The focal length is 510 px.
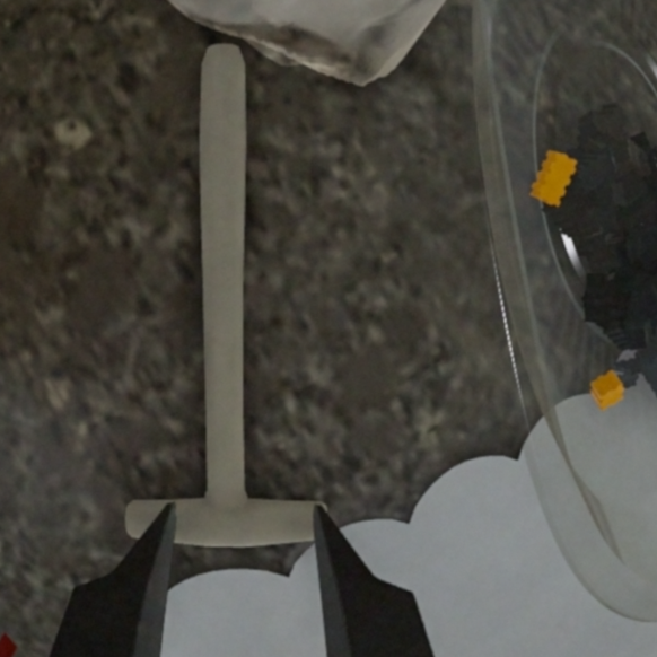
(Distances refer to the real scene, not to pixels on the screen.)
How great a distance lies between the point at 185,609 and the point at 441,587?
80 mm

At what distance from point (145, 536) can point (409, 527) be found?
84 mm

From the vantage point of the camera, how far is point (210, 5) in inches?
4.33

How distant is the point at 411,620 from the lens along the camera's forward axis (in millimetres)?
70

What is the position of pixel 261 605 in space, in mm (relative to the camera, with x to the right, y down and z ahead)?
(-18, 85, 140)

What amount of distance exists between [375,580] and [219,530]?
0.193 feet

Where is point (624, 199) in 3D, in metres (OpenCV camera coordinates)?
(0.087, -0.034, 0.129)

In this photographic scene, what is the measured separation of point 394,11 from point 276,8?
3.2 centimetres

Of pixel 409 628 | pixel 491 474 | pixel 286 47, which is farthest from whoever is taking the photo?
pixel 491 474

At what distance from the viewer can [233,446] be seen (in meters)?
0.127

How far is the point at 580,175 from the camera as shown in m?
0.125

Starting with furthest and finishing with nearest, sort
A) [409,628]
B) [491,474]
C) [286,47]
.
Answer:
[491,474] → [286,47] → [409,628]

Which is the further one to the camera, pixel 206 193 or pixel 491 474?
pixel 491 474

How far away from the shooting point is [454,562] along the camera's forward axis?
0.485 ft

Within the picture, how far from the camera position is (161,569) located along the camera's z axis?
8.5 centimetres

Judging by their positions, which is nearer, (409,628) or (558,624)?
(409,628)

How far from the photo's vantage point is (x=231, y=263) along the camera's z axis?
0.123 metres

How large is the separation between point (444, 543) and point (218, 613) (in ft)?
0.234

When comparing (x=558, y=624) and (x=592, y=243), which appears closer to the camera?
(x=592, y=243)

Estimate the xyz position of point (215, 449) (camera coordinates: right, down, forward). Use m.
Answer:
(-0.028, 0.031, 0.126)

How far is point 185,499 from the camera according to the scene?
0.430 ft

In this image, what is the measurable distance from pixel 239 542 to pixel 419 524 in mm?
53

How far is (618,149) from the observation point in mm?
128
